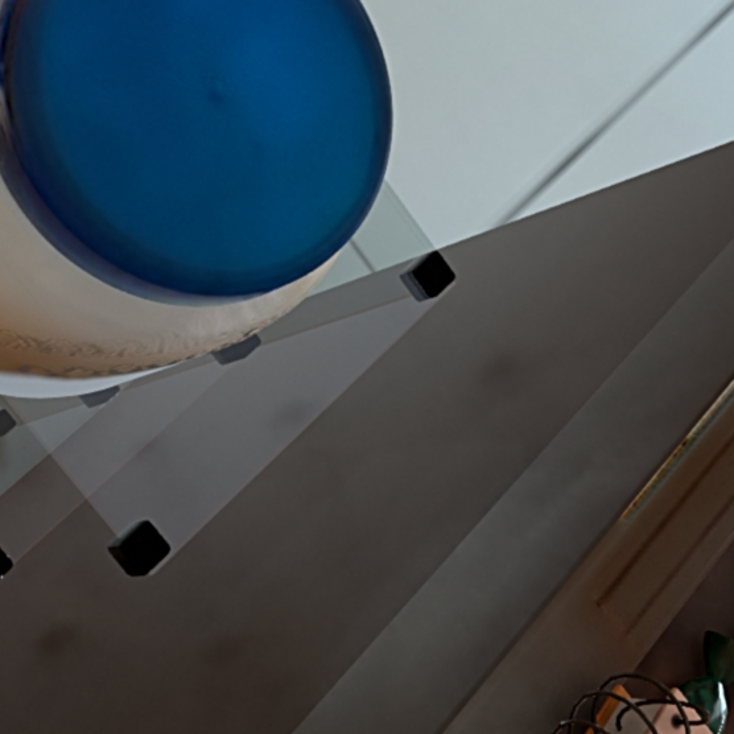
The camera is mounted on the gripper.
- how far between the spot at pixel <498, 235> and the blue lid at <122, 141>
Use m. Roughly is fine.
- Around 0.42 meters
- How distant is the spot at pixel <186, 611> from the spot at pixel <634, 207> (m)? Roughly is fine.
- Around 0.26 meters
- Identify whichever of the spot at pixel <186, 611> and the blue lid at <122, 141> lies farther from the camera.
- The spot at pixel <186, 611>
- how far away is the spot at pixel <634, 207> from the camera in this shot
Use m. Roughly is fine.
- Around 0.69 meters
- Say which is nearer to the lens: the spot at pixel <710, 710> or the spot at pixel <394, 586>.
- The spot at pixel <710, 710>
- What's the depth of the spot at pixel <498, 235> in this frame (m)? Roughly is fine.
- Around 0.82 meters
